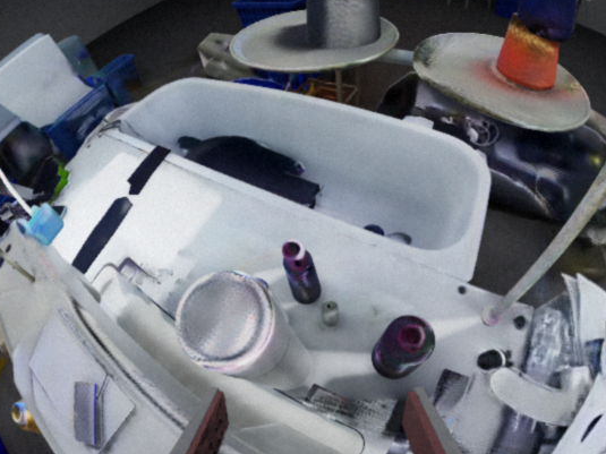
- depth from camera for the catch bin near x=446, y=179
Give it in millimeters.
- 586 mm
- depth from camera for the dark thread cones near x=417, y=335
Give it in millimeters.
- 236 mm
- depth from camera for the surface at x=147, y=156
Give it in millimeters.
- 576 mm
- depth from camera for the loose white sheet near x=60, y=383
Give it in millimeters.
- 128 mm
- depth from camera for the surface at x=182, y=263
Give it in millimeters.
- 422 mm
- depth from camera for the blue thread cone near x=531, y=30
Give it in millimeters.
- 94 mm
